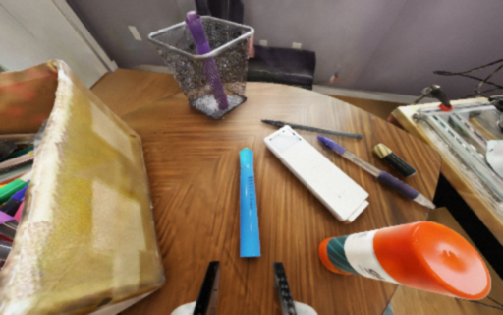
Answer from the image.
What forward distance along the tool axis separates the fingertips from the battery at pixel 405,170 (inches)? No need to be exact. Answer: That'd be 3 in.
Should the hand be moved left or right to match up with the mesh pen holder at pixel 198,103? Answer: For the mesh pen holder at pixel 198,103, it's left.
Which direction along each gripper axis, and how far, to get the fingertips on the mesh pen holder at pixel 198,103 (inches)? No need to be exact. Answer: In the end effector's frame, the offset from the fingertips to the mesh pen holder at pixel 198,103 is 3 in left, 6 in up and 7 in forward.
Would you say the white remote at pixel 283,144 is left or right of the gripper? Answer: From what I can see, right.
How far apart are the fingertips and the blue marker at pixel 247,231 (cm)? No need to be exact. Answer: roughly 4 cm
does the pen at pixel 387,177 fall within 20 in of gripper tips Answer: yes
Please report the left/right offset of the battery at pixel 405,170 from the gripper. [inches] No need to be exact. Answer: Approximately 7 in right.
